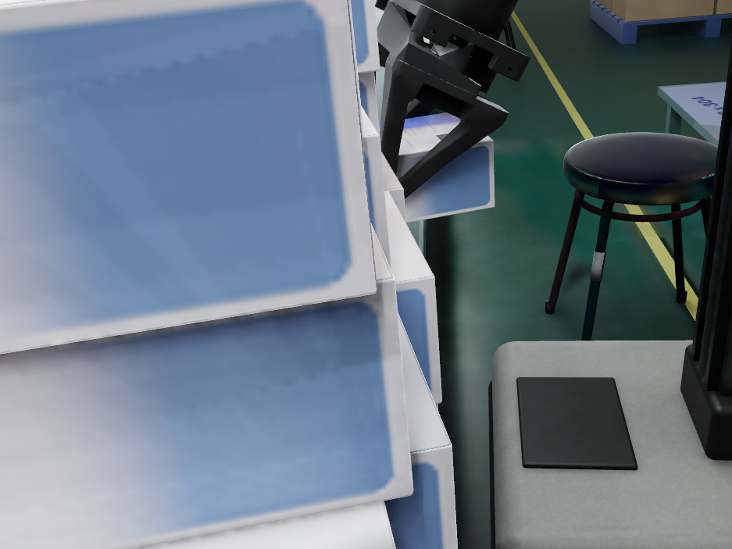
In terms of depth, which comes first from the camera: the black round stool at [687, 162] or point [711, 526]? Answer: point [711, 526]
Distance, point [173, 218] to the black round stool at [687, 162]? No need to be exact. Answer: 1.36m
Point [671, 258] — depth? No need to be exact. Answer: 1.88m
